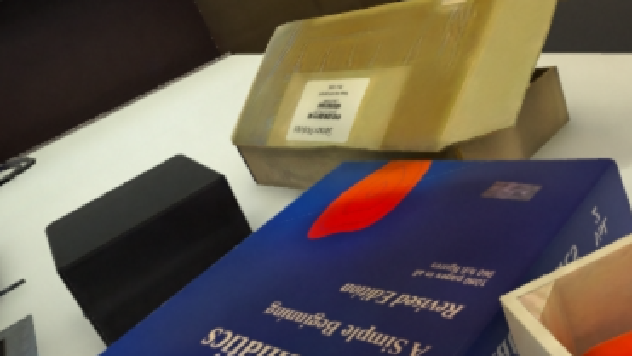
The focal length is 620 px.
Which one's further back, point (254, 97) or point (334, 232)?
point (254, 97)

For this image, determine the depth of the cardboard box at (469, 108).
approximately 36.1 cm

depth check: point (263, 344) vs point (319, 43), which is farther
point (319, 43)

